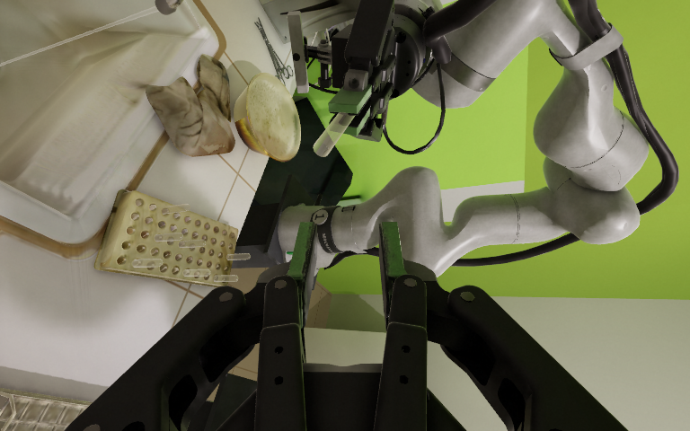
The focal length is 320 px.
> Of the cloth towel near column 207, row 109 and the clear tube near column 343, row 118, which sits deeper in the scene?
The cloth towel is farther.
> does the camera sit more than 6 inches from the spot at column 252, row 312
No.
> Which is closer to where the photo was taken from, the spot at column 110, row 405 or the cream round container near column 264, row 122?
The spot at column 110, row 405 is closer.
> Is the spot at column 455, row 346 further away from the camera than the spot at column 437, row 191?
No.
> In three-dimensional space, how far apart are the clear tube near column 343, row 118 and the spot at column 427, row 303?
I'd say 6.3 inches.
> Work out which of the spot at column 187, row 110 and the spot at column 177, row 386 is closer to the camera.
Pretty sure it's the spot at column 177, row 386.
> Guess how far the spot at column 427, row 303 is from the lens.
Maybe 4.5 inches.
